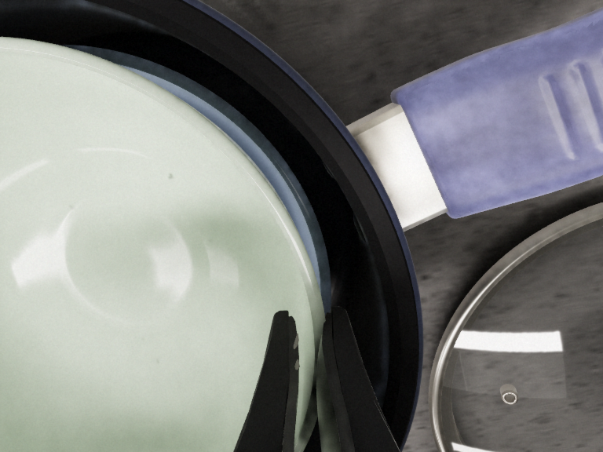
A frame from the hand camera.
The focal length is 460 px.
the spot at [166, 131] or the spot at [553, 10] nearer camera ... The spot at [166, 131]
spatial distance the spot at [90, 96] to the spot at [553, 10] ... 150 mm
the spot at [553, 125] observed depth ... 86 mm
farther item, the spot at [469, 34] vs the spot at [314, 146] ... The spot at [469, 34]
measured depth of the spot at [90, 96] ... 122 mm
